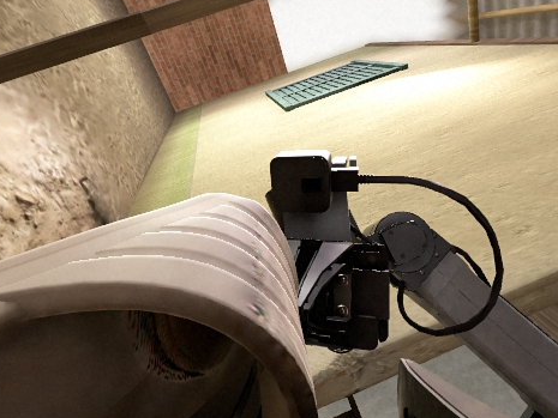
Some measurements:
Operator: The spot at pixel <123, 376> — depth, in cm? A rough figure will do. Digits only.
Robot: 11
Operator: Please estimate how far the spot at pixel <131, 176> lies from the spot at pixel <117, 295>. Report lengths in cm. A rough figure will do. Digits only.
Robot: 199
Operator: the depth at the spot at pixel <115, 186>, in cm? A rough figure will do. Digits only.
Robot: 160
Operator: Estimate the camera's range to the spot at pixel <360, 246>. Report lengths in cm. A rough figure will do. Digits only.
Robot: 23
